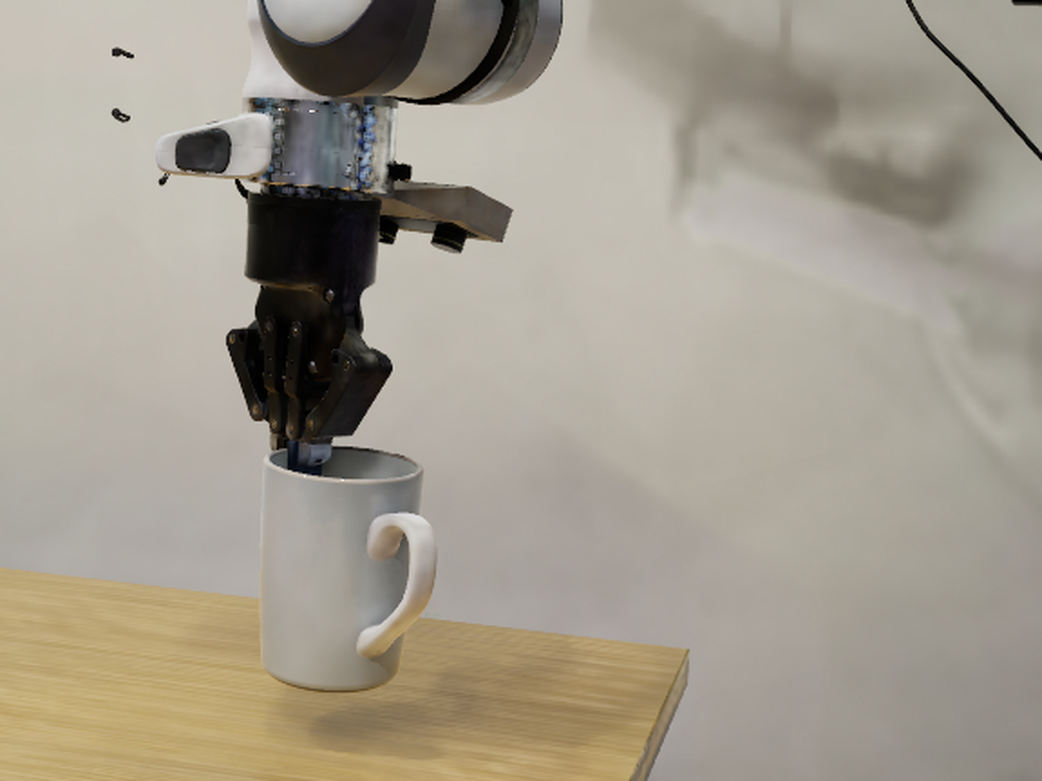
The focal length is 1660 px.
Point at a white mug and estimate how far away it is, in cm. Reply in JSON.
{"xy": [324, 543], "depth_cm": 89.0}
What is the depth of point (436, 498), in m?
1.347
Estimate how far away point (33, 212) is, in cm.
140.5
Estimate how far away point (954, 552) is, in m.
1.249
